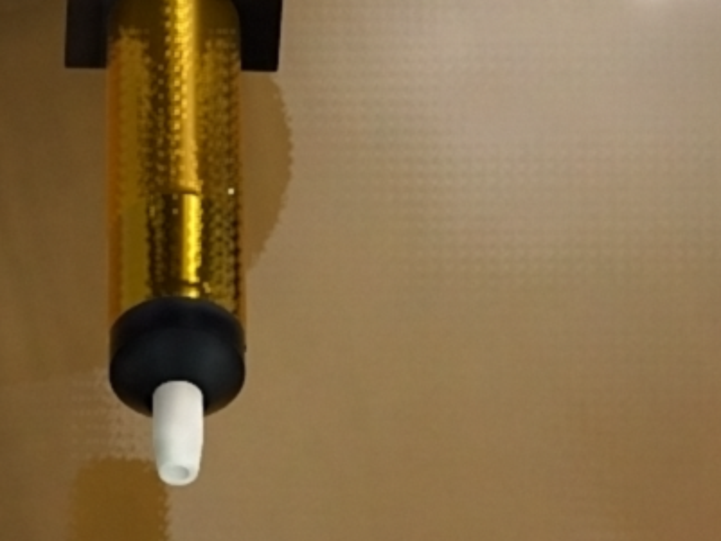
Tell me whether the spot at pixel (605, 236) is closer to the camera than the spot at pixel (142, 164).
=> no
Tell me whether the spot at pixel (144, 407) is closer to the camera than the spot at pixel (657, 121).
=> yes
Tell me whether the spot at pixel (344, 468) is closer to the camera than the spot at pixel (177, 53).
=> no
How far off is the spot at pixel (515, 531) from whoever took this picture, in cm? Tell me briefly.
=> 72.2 centimeters.
